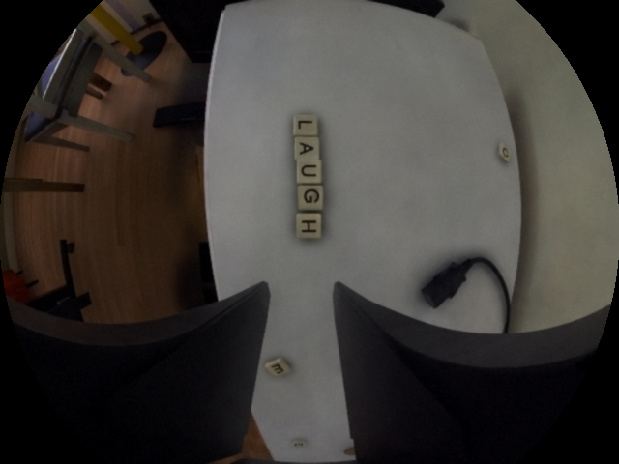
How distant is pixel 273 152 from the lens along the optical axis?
16.0cm

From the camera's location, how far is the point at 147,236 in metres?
0.748

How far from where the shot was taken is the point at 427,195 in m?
0.169

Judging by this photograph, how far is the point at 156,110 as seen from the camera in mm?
660

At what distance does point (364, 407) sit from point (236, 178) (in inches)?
6.51

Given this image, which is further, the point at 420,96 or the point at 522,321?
the point at 522,321

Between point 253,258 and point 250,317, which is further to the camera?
point 253,258

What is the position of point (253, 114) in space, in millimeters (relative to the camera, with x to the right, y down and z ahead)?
(-46, -97, 155)

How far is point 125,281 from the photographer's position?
761mm

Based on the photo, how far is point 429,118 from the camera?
0.161 m

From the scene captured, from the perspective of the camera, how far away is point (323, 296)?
0.174m

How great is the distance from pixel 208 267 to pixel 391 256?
2.142ft

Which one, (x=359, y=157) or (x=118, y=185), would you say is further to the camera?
(x=118, y=185)

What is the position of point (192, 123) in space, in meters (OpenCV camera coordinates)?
(-0.479, -0.447, 0.711)

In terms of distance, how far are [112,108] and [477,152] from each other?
1.440m

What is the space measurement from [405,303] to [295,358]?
117mm

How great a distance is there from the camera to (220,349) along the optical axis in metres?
0.044
